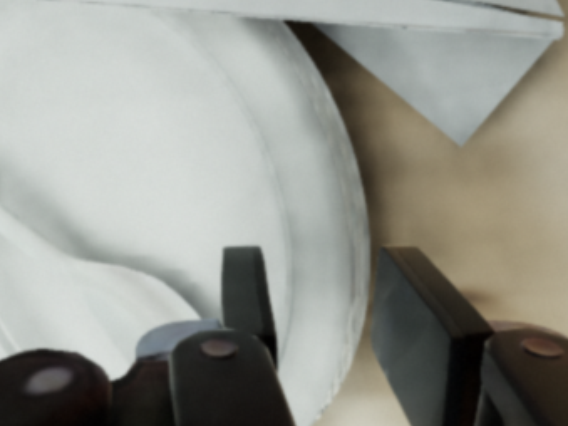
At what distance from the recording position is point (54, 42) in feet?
0.529

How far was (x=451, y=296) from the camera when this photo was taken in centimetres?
9.3

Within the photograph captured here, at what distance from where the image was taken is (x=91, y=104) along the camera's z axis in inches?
6.31

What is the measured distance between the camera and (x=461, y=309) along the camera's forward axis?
0.088m

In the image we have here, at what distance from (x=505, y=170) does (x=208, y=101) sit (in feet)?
0.220

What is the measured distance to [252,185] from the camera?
141mm

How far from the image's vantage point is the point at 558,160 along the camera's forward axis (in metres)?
0.123

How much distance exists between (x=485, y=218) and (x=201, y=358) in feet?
0.281

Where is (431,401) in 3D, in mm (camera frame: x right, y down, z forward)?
(21, 27, 87)

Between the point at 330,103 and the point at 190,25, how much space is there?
0.034 meters

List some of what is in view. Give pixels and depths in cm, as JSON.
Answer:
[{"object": "white plastic spoon", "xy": [106, 285], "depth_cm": 16.8}]

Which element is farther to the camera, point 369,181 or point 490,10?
point 369,181

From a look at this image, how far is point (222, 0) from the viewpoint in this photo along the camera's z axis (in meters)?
0.108

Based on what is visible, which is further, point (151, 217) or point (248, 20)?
point (151, 217)

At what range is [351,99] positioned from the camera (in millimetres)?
140

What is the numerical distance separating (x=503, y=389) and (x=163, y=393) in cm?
3.8

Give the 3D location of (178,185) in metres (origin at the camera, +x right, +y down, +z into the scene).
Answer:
(-0.028, -0.007, 0.152)
